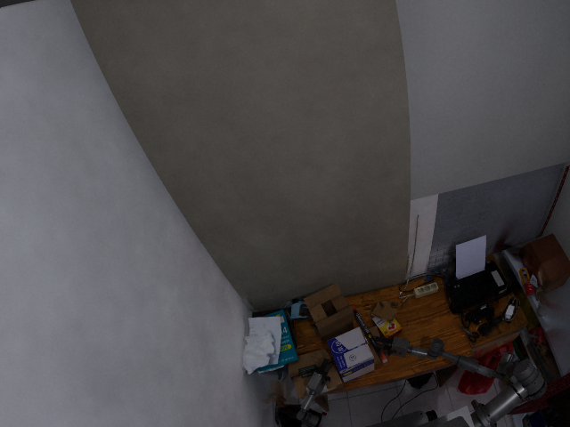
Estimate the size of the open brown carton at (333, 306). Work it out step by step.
Real size ~ 20.3 cm
Opposite edges: (312, 317), (346, 300)
Size in pixels = sqrt((346 - 312)**2 + (317 - 300)**2) = 38 px
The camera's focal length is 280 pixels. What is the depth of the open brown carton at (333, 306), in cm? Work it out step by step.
Distance = focal length * real size / size in pixels = 280 * 20.3 / 38 = 149.6 cm
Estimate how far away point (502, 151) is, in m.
1.060
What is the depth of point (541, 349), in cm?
103.9
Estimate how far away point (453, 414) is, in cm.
59.4
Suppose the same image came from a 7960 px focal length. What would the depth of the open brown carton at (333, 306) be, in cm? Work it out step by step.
Distance = focal length * real size / size in pixels = 7960 * 20.3 / 38 = 4252.3 cm
